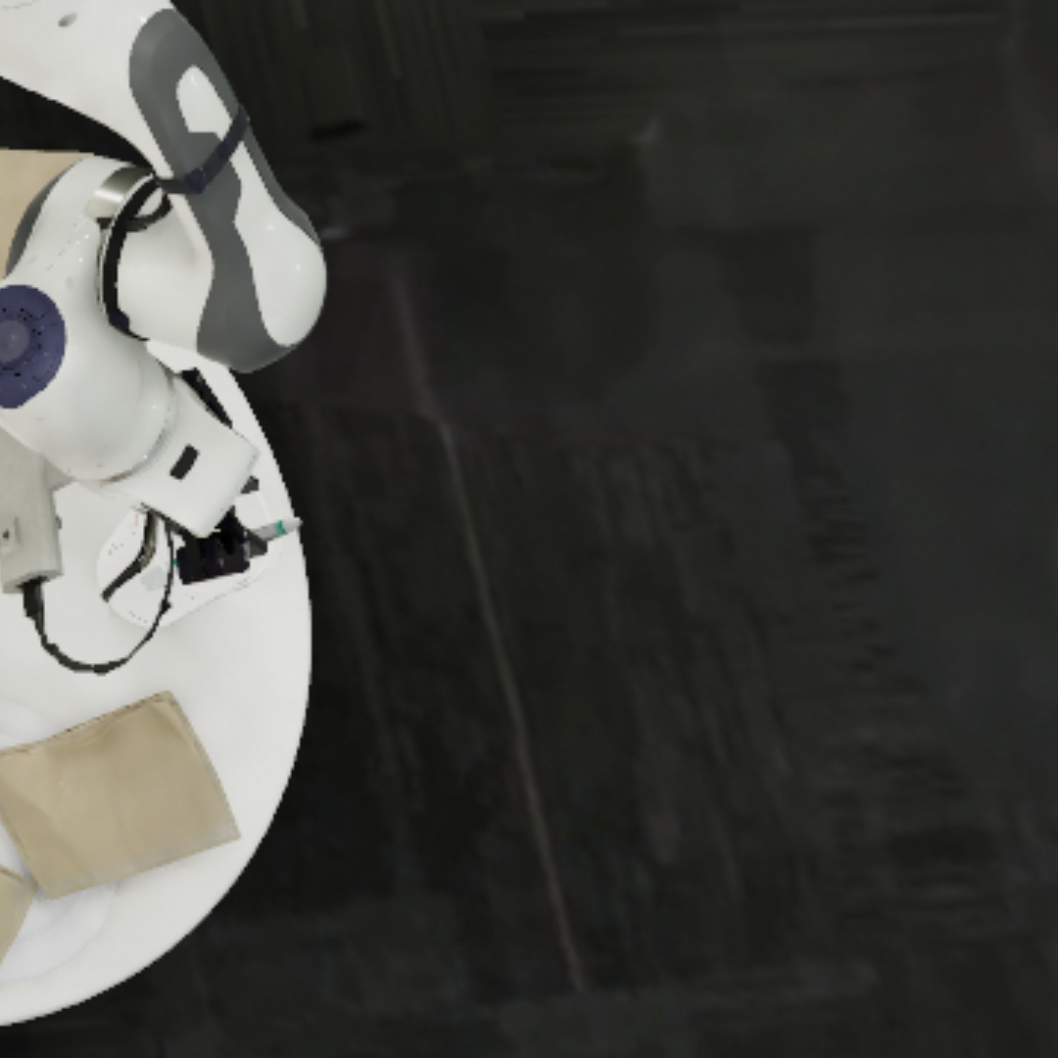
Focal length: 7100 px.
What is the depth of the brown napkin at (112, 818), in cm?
451.4
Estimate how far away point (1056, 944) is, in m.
5.574
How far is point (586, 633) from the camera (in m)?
5.499
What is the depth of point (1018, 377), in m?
5.750
